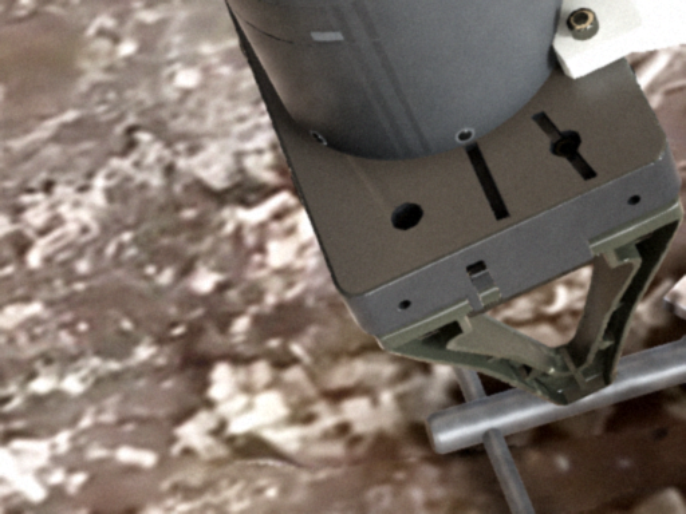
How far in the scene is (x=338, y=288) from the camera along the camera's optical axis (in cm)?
44.8

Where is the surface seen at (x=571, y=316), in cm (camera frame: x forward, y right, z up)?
(59.8, 5.4, -1.4)

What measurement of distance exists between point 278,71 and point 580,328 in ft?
0.350

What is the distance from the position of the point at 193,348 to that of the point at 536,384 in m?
0.104

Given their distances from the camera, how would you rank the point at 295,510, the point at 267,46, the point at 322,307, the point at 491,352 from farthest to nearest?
the point at 322,307 > the point at 295,510 > the point at 491,352 > the point at 267,46

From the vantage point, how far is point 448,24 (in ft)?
1.421

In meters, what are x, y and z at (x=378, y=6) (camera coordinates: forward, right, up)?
(0.425, 0.006, 0.042)

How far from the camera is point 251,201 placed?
0.629m

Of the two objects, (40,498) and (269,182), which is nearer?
(40,498)

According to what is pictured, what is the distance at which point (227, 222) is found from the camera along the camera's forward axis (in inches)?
24.61

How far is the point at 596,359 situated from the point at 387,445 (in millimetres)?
66

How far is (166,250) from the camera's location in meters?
0.621

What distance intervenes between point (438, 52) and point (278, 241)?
0.189 m

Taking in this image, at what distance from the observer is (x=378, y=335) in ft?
1.556

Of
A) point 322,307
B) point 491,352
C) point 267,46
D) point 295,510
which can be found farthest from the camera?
point 322,307

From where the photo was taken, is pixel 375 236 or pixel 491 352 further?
pixel 491 352

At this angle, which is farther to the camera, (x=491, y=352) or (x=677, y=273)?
(x=677, y=273)

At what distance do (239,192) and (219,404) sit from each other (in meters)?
0.066

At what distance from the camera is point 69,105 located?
655mm

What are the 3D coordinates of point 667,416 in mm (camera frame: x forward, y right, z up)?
(578, 74, -36)

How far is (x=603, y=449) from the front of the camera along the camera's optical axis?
0.573 meters

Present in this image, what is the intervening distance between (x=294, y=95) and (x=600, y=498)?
152 millimetres

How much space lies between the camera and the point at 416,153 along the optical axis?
45.7cm
